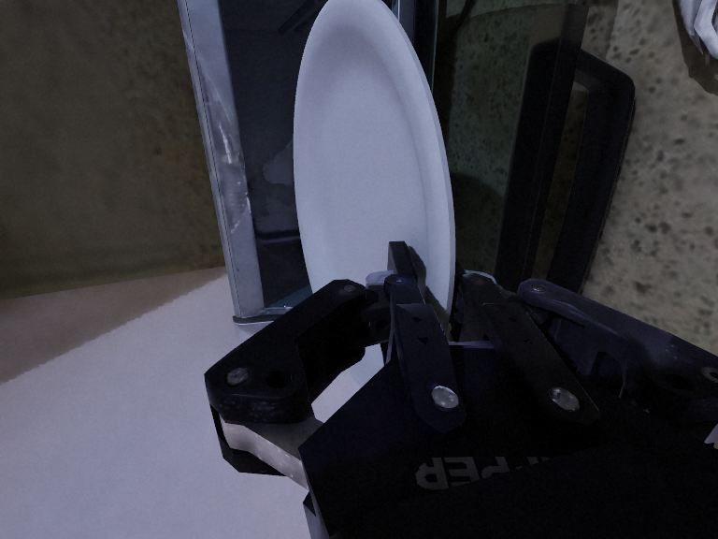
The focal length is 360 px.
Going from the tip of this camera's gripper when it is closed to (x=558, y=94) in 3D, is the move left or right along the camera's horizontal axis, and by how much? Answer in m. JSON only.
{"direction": "right", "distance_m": 0.065}

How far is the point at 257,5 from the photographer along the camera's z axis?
1.042 feet

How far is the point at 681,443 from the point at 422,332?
0.056m

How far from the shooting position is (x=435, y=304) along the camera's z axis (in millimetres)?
131

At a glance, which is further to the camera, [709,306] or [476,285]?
[709,306]

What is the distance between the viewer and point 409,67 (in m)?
0.121

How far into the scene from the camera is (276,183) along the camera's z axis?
523 millimetres

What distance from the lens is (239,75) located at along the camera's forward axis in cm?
44.8

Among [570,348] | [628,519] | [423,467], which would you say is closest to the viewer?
[628,519]

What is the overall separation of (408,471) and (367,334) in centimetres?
6.2

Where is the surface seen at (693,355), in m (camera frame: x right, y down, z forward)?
(0.086, 0.022, 0.092)

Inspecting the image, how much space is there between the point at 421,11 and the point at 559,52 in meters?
0.176

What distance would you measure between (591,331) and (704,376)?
1.01 inches

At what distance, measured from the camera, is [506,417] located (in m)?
0.074

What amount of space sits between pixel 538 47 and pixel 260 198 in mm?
418

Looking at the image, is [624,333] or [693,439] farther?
[624,333]

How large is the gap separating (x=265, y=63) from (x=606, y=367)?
0.486 meters

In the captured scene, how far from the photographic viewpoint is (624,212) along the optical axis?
0.202 meters

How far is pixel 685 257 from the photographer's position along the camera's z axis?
17.8cm

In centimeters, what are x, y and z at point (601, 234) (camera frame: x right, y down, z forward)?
(14.6, -2.1, 21.6)

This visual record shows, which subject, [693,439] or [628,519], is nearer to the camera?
[628,519]

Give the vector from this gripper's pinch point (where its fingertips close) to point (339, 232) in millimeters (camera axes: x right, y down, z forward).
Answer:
(-41, -23, 93)

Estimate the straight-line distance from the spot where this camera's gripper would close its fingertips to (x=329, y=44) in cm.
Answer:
12.7

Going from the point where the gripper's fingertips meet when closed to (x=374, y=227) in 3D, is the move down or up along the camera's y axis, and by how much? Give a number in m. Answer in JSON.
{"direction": "up", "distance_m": 0.020}

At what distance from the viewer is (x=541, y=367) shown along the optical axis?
80 millimetres

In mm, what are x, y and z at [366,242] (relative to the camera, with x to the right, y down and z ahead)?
(5, -16, 219)

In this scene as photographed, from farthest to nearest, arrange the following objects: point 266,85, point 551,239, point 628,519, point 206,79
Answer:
point 266,85 → point 206,79 → point 551,239 → point 628,519
